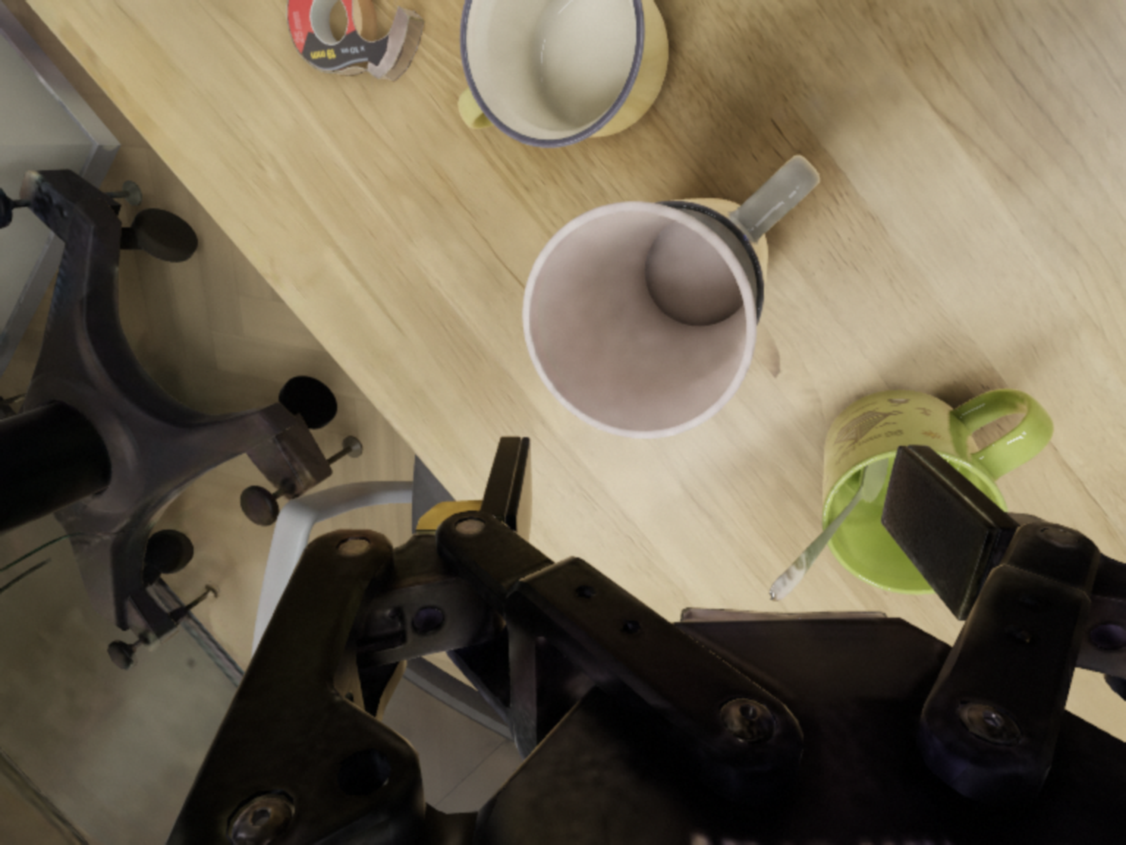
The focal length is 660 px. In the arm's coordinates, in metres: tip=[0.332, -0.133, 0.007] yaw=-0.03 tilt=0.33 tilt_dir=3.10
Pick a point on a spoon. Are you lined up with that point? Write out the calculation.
Spoon: pixel (795, 571)
Where the gripper would land: (742, 351)
Error right in the image: about 0.035 m
Error up in the image: about -0.117 m
Image right, in the arm's axes = (cos(yaw), sin(yaw)) = (cos(-0.03), sin(-0.03)) = (1.000, -0.030)
Image up, in the arm's axes = (-sin(yaw), cos(yaw)) = (0.030, 1.000)
Move = error right * image right + error up * image up = 0.035 * (1.000, -0.030) + (-0.117) * (0.030, 1.000) = (0.031, -0.118) m
Target = tip + move = (0.332, -0.133) + (0.031, -0.118) = (0.363, -0.251) m
Length of the move = sqrt(0.031^2 + (-0.118)^2) = 0.122 m
Lined up (within 0.02 m)? 0.122 >= 0.02, so no
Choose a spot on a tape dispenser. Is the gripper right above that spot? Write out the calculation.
Tape dispenser: pixel (357, 38)
Where the gripper would land: (742, 351)
Error right in the image: about -0.274 m
Error up in the image: about 0.133 m
Image right, in the arm's axes = (cos(yaw), sin(yaw)) = (cos(-0.03), sin(-0.03)) = (1.000, -0.030)
Image up, in the arm's axes = (-sin(yaw), cos(yaw)) = (0.030, 1.000)
Move = error right * image right + error up * image up = -0.274 * (1.000, -0.030) + 0.133 * (0.030, 1.000) = (-0.270, 0.141) m
Target = tip + move = (0.332, -0.133) + (-0.270, 0.141) = (0.062, 0.008) m
Length of the move = sqrt((-0.270)^2 + 0.141^2) = 0.305 m
Lined up (within 0.02 m)? 0.305 >= 0.02, so no
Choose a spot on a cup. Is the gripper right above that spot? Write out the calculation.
Cup: pixel (764, 216)
Where the gripper would land: (742, 351)
Error right in the image: about -0.002 m
Error up in the image: about 0.042 m
Image right, in the arm's axes = (cos(yaw), sin(yaw)) = (cos(-0.03), sin(-0.03)) = (1.000, -0.030)
Image up, in the arm's axes = (-sin(yaw), cos(yaw)) = (0.030, 1.000)
Move = error right * image right + error up * image up = -0.002 * (1.000, -0.030) + 0.042 * (0.030, 1.000) = (-0.001, 0.042) m
Target = tip + move = (0.332, -0.133) + (-0.001, 0.042) = (0.331, -0.091) m
Length of the move = sqrt((-0.001)^2 + 0.042^2) = 0.042 m
Lined up (within 0.02 m)? 0.042 >= 0.02, so no
